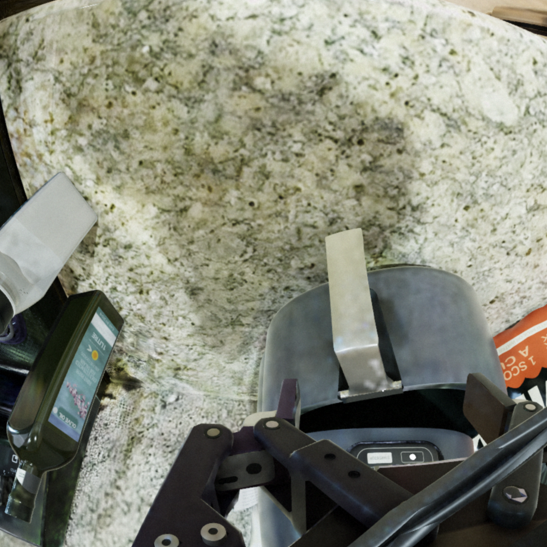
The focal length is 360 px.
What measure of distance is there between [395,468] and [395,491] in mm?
19

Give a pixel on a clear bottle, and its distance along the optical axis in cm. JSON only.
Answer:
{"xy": [37, 227], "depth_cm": 28.5}

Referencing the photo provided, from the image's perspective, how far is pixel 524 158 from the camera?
0.27m

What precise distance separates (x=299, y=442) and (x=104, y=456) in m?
0.57

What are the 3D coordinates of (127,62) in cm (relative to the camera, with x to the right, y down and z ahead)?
(-13.1, -18.6, 25.8)

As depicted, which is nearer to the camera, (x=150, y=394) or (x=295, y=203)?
(x=295, y=203)

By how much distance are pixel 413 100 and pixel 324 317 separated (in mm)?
215

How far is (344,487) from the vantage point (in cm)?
6.8

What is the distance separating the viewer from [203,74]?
26.6 cm

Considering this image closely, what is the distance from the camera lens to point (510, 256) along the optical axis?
352mm

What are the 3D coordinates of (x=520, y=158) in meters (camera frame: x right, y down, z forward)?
(0.235, -0.119, 0.274)

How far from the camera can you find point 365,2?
213 millimetres

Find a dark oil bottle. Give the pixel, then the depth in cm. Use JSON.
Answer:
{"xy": [53, 437], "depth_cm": 30.7}

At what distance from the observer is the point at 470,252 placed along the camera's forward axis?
1.169ft

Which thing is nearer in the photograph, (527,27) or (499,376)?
(499,376)

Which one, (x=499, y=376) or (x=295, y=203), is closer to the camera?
(x=499, y=376)

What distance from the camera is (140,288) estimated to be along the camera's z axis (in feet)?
1.45

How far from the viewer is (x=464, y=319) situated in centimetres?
29.0

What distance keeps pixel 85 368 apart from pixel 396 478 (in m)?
0.41
